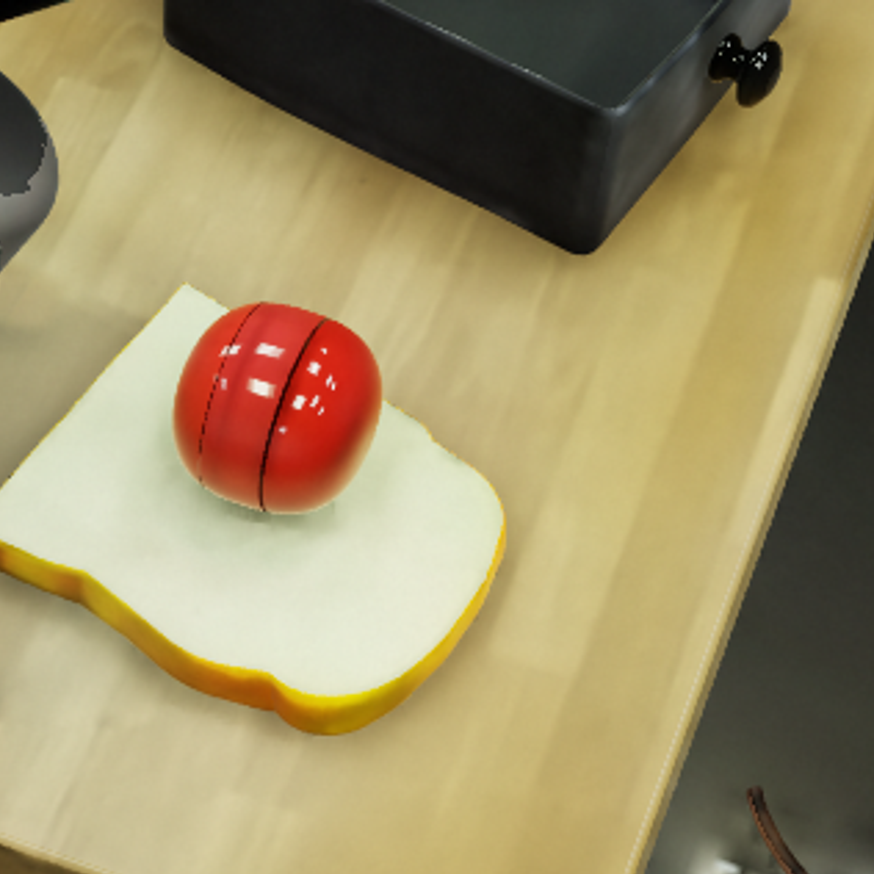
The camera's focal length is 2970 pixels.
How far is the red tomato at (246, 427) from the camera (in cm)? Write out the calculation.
True size ≈ 5.7 cm
Edge pixels: (222, 497), (290, 304)
Size in the image = √((290 − 222)² + (497 − 304)²) = 205 px
Depth = focal length × true size / size in the image = 2970 × 5.7 / 205 = 82.6 cm
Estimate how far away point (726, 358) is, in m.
0.91
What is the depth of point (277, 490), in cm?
81.3
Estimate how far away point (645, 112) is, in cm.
89.1
